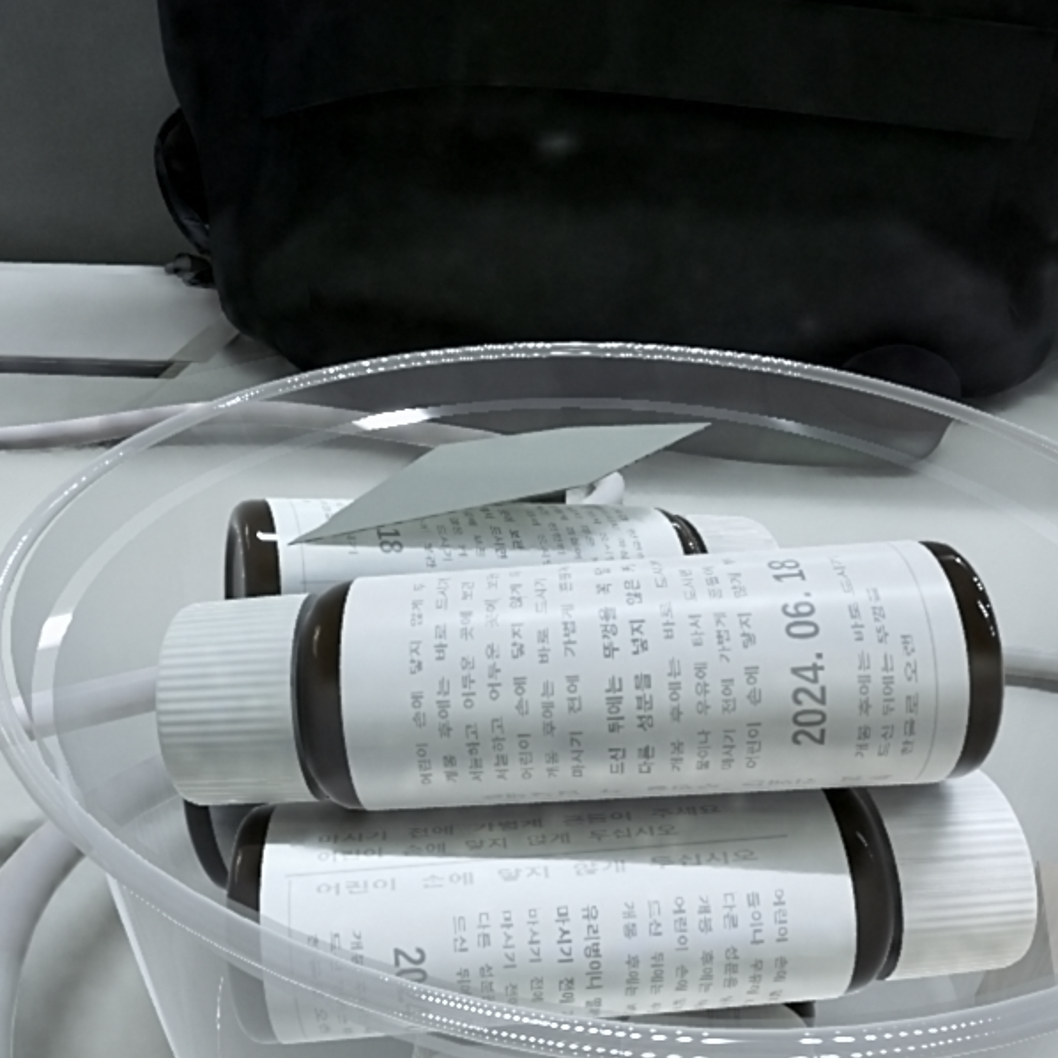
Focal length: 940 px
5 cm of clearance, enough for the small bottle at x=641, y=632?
Yes.
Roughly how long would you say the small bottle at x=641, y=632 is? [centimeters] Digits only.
6
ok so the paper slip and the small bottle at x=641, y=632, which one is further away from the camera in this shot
paper slip
